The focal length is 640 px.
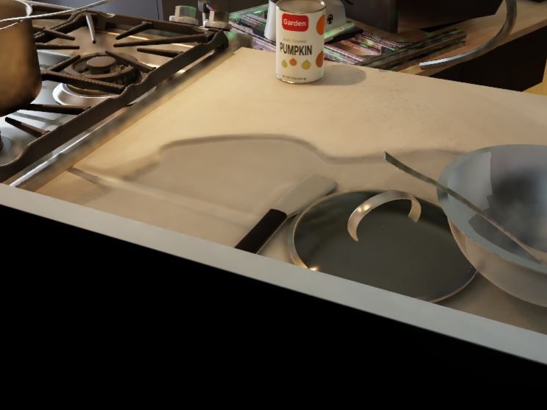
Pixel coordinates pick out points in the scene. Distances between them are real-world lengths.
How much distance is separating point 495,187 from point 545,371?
292 mm

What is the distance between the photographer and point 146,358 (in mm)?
537

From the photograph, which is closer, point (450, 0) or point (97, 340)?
point (97, 340)

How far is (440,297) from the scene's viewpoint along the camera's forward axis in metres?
0.552

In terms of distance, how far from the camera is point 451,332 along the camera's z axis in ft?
1.281

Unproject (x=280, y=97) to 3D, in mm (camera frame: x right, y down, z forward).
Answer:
(11, -156, 922)

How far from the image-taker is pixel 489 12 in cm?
159.1

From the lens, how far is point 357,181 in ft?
2.385

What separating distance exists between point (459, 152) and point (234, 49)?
47.8cm

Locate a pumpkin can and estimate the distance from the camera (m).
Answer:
[302, 50], 0.930 m

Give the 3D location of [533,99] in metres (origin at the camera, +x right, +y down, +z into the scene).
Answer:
(0.379, -0.155, 0.915)

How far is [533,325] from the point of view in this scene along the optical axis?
21.05 inches

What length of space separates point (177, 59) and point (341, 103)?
0.250 metres

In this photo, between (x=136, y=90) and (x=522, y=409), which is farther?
(x=136, y=90)

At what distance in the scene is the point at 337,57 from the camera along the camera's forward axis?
139.1 cm

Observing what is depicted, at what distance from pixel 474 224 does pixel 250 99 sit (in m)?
0.416

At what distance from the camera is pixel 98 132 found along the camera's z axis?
0.807 m

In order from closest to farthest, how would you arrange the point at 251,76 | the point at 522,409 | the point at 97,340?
the point at 522,409 < the point at 97,340 < the point at 251,76
